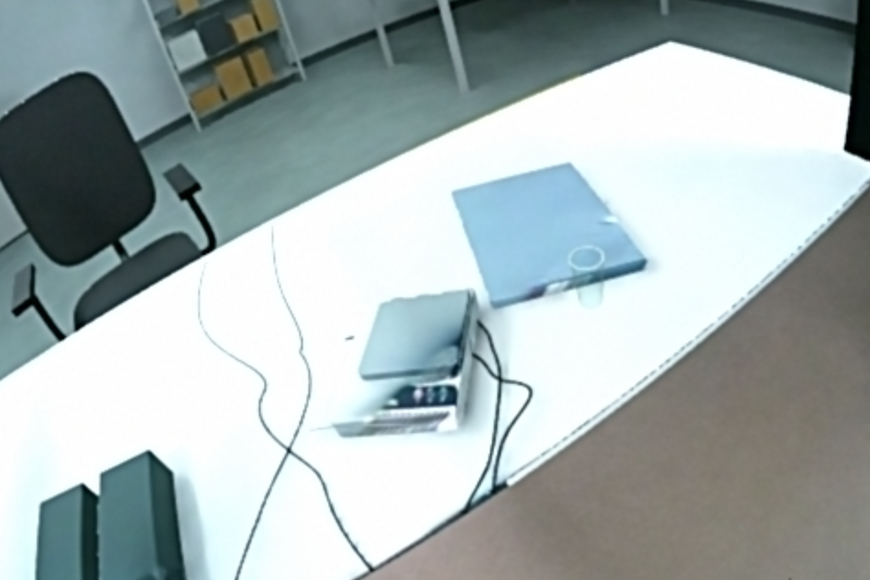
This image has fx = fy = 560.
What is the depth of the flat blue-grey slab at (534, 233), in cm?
82.1
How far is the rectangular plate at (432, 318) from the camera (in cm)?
68.3
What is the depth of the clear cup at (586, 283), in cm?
69.5
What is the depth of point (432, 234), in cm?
89.4
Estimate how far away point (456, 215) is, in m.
0.921
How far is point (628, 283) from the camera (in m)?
0.715
